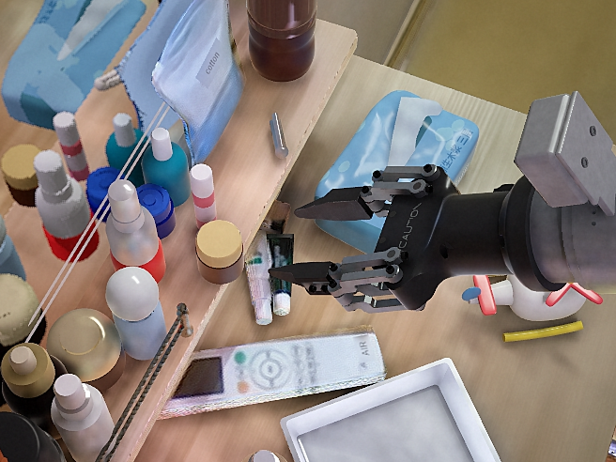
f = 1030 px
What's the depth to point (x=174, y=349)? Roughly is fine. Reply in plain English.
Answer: Somewhere near 0.74 meters.
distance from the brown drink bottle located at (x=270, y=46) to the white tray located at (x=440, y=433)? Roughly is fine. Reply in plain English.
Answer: About 0.34 meters apart.
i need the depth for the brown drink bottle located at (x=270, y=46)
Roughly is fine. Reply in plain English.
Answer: The depth is 0.82 meters.
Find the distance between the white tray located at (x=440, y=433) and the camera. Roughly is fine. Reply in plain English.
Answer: I'd estimate 0.81 meters.
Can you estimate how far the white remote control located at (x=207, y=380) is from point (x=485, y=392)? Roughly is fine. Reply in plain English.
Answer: About 0.23 meters.
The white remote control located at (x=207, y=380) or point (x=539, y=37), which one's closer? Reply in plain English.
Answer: The white remote control located at (x=207, y=380) is in front.
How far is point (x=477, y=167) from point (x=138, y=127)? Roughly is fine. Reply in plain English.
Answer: Just about 0.35 meters.
